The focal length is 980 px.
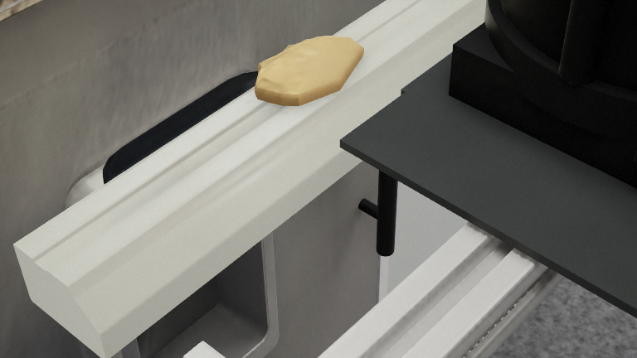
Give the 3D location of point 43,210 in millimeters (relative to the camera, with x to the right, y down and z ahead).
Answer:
(-116, 13, 414)

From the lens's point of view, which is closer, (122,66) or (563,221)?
(563,221)

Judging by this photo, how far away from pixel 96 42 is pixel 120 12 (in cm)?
1.6

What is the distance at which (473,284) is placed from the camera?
0.740 ft

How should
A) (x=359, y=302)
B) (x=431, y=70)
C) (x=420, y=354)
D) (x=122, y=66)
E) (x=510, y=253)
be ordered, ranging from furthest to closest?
(x=359, y=302) → (x=122, y=66) → (x=431, y=70) → (x=510, y=253) → (x=420, y=354)

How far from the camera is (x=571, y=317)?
0.986m

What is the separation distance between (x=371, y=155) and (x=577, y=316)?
0.797 metres

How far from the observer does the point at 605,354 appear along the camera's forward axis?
952mm

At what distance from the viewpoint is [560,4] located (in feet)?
0.729

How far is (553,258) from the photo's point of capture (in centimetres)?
21.7

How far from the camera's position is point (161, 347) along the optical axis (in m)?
0.579

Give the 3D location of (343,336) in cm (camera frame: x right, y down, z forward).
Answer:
(0.5, 3.3, 20.7)

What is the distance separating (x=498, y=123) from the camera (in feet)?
0.826

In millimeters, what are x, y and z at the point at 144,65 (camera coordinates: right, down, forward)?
(-75, -49, 421)

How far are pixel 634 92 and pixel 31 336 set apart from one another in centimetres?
31.3

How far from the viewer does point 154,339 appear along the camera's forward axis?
1.870 feet

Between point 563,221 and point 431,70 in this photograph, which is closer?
point 563,221

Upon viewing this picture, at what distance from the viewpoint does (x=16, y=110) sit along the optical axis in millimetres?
379

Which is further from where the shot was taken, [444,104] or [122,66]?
[122,66]

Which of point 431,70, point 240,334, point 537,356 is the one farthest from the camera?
point 537,356

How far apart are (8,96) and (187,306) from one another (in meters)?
0.237

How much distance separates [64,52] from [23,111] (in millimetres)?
28

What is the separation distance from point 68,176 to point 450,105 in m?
0.213
